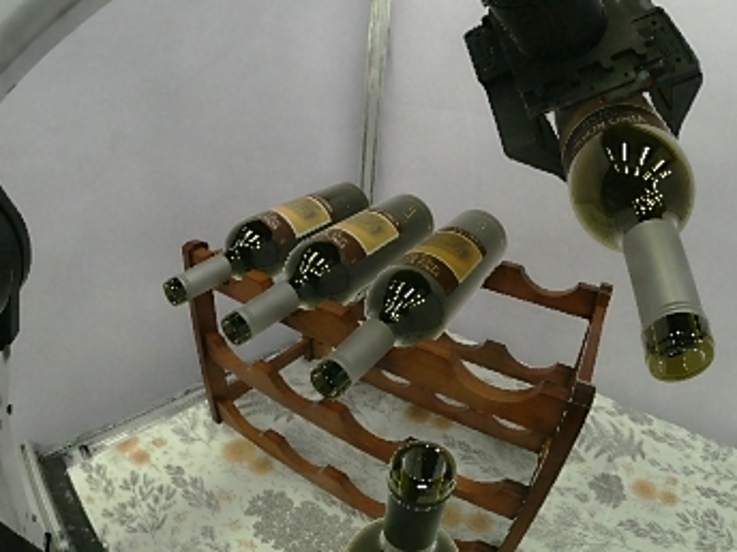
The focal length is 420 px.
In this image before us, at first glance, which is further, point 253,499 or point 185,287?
point 253,499

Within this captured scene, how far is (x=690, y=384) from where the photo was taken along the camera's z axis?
0.53 m

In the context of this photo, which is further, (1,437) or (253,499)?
(253,499)

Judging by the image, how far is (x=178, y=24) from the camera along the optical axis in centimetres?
45.4

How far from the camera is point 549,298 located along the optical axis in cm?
43.8

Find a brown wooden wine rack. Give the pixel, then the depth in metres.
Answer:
(568, 392), 0.251 metres

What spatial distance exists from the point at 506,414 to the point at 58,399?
23.80 inches

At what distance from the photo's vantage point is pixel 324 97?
0.69 metres

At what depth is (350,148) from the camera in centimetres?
78.7

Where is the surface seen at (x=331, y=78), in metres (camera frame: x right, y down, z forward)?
(-0.071, -0.356, 0.688)

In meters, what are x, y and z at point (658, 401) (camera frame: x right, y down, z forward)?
(0.499, 0.222, 0.573)

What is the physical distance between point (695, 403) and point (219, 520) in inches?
29.11

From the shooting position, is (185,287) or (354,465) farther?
(354,465)

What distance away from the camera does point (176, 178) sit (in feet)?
1.79

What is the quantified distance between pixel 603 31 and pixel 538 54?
38 millimetres

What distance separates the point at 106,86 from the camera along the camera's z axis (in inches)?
16.43

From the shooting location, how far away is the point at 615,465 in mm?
482

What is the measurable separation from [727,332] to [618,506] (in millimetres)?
320
